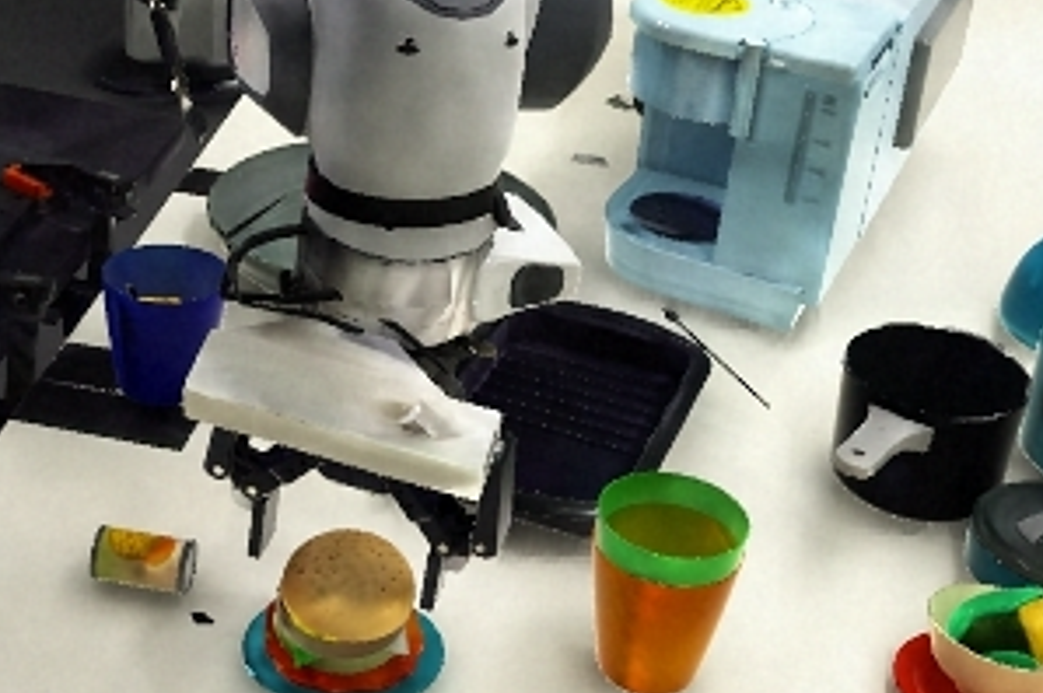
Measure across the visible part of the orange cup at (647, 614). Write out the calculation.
Actual size: about 6.5 cm
Edge pixels: (591, 604), (717, 628)
Size in pixels = sqrt((717 - 591)^2 + (628 - 604)^2) = 128 px
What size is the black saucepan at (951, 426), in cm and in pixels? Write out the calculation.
Actual size: about 10.8 cm
Edge pixels: (836, 407), (1016, 437)
Size in pixels = sqrt((1016 - 836)^2 + (437 - 407)^2) = 182 px
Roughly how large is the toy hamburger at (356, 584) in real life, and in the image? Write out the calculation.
Actual size: about 6.6 cm
Edge pixels: (280, 584), (415, 584)
Size in pixels = 415 - 280 = 135 px
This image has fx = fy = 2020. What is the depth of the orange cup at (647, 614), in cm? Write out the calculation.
Depth = focal length * actual size / size in pixels = 2020 * 6.5 / 128 = 102.6 cm
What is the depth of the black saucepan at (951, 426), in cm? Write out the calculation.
Depth = focal length * actual size / size in pixels = 2020 * 10.8 / 182 = 119.9 cm
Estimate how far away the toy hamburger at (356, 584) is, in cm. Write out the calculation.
Depth = focal length * actual size / size in pixels = 2020 * 6.6 / 135 = 98.8 cm
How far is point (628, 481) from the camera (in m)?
1.05
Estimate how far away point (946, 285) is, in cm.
153.4
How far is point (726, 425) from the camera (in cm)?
129.9
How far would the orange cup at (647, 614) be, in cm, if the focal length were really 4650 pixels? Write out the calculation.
Depth = focal length * actual size / size in pixels = 4650 * 6.5 / 128 = 236.1 cm
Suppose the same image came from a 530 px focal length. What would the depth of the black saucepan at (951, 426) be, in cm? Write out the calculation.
Depth = focal length * actual size / size in pixels = 530 * 10.8 / 182 = 31.5 cm
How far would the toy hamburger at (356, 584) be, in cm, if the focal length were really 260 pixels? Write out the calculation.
Depth = focal length * actual size / size in pixels = 260 * 6.6 / 135 = 12.7 cm
